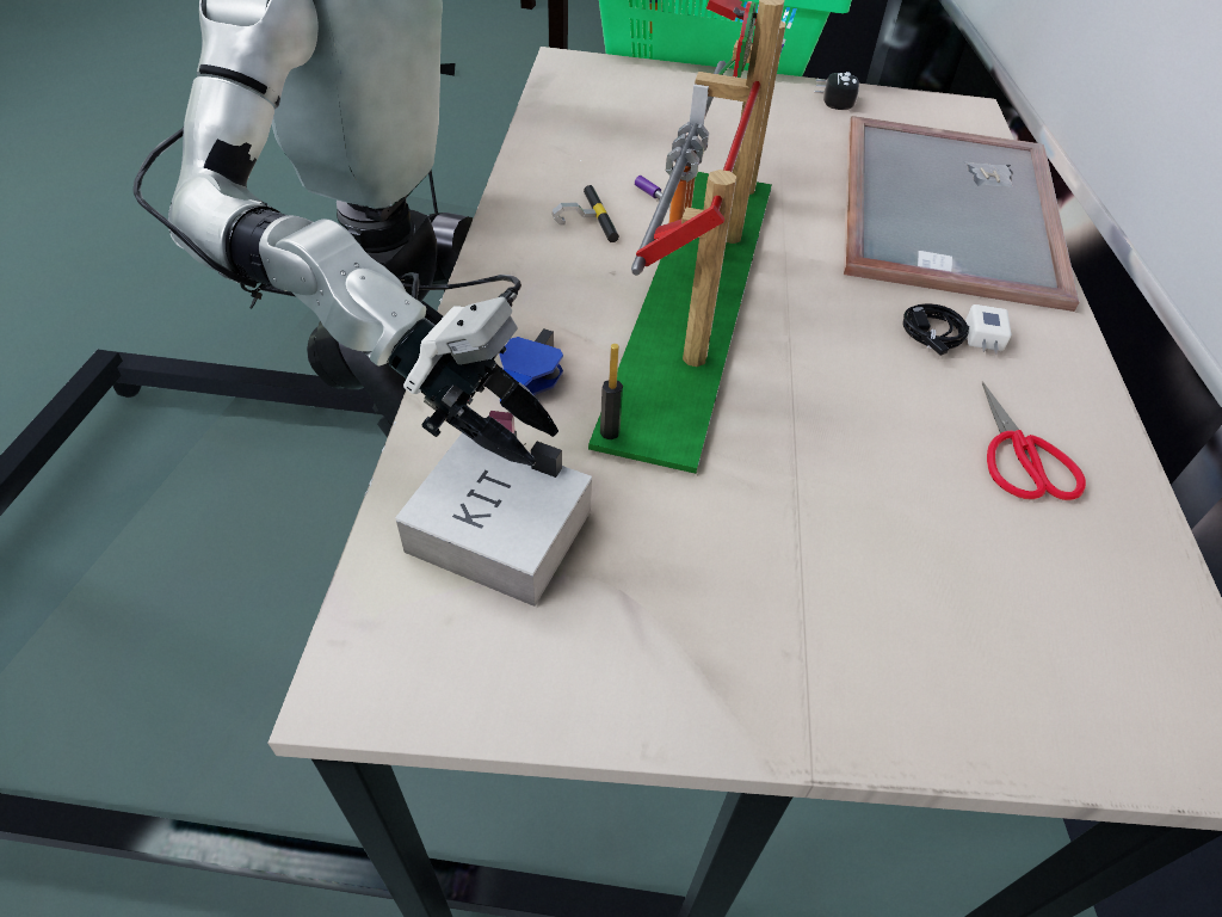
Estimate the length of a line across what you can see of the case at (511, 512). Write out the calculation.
True size ≈ 13.6 cm
Opposite edges: (426, 477), (574, 539)
Apparent size = √((574 - 426)² + (539 - 477)²) = 160 px
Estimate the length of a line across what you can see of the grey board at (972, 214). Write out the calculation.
True size ≈ 27.6 cm
Opposite edges: (846, 196), (1063, 228)
Apparent size = √((1063 - 846)² + (228 - 196)²) = 219 px
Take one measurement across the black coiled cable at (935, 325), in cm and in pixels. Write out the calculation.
True size ≈ 7.0 cm
Opposite edges: (908, 308), (962, 342)
Apparent size = √((962 - 908)² + (342 - 308)²) = 64 px
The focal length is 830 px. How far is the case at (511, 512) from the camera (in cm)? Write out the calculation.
Depth = focal length · true size / apparent size = 830 · 13.6 / 160 = 70.5 cm
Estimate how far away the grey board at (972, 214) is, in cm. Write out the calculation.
Depth = focal length · true size / apparent size = 830 · 27.6 / 219 = 104.6 cm
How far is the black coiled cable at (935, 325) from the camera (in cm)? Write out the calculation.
Depth = focal length · true size / apparent size = 830 · 7.0 / 64 = 90.8 cm
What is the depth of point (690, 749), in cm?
61.3
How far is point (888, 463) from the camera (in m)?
0.808
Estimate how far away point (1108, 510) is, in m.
0.780
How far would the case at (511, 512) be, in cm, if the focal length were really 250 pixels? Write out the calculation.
Depth = focal length · true size / apparent size = 250 · 13.6 / 160 = 21.2 cm
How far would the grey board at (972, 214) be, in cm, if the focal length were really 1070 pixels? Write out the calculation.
Depth = focal length · true size / apparent size = 1070 · 27.6 / 219 = 134.8 cm
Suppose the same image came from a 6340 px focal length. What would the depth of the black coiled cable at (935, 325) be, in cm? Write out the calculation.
Depth = focal length · true size / apparent size = 6340 · 7.0 / 64 = 693.4 cm
